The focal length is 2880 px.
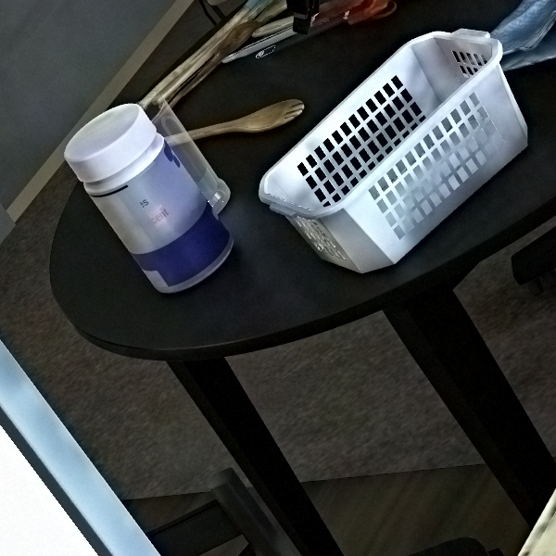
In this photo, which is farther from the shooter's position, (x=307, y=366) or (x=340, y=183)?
(x=307, y=366)

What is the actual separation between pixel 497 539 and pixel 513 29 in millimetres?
898

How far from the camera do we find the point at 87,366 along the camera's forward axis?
5200 millimetres

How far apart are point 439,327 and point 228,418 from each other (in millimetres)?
711

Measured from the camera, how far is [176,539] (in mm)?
2727

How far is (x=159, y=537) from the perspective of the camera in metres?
2.726

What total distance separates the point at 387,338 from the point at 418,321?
60.01 inches

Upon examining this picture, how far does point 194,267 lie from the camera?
3370 millimetres

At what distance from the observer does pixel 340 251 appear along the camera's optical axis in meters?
3.166

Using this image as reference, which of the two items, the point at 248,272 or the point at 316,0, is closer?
the point at 248,272

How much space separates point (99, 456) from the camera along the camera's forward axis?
4896 millimetres

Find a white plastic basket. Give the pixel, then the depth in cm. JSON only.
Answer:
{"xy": [439, 176], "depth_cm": 325.9}

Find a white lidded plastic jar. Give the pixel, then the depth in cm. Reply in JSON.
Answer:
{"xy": [109, 170], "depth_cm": 330.4}

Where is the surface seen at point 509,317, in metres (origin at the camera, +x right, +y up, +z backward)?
(0.363, -0.062, -4.521)

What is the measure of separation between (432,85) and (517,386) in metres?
1.103

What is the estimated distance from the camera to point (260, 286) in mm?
3287

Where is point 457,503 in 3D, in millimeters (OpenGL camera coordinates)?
(260, -327, -4177)

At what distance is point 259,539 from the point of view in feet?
8.929

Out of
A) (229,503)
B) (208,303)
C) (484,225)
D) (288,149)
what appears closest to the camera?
(229,503)
